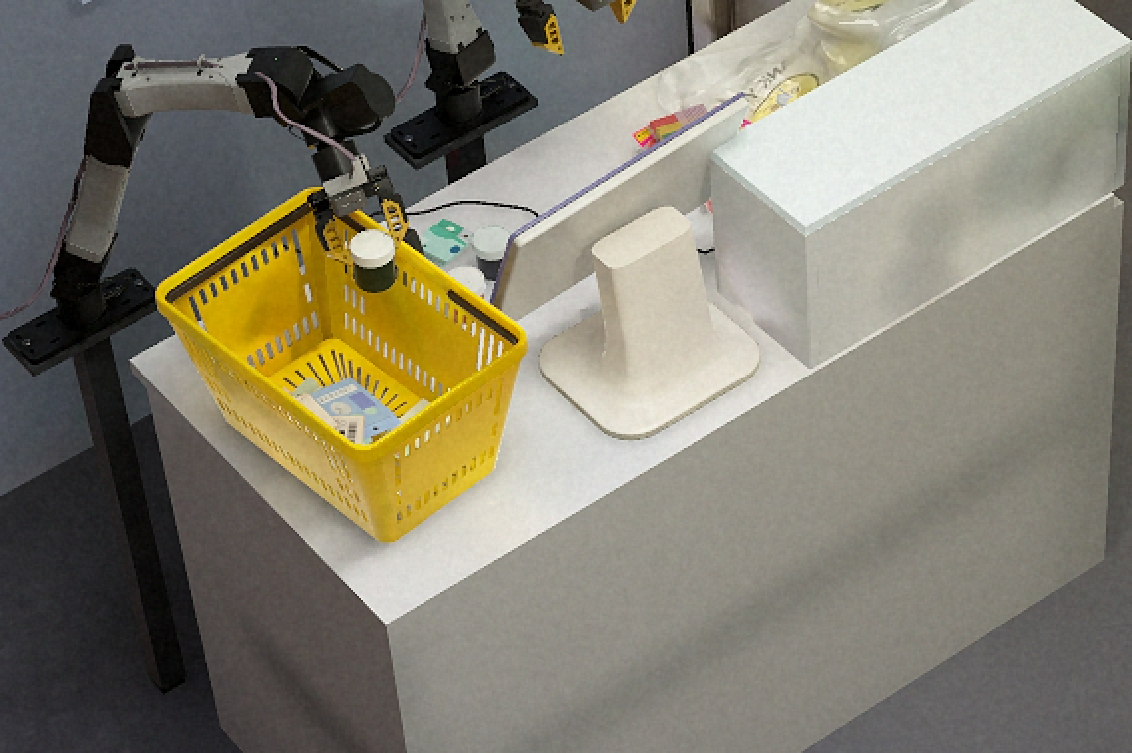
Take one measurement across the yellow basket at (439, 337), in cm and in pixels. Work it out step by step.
Real size ≈ 45.2 cm
Opposite edges: (214, 249), (493, 468)
Apparent size = √((493 - 214)² + (468 - 249)²) = 355 px
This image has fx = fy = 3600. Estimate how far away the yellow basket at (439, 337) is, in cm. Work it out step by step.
Distance from the camera = focal length · real size / apparent size = 3600 · 45.2 / 355 = 458.4 cm
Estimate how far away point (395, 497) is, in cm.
441.2
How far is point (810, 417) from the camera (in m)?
4.685
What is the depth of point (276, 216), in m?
4.603
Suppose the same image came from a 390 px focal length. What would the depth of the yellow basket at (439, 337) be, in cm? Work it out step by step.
Distance from the camera = focal length · real size / apparent size = 390 · 45.2 / 355 = 49.7 cm
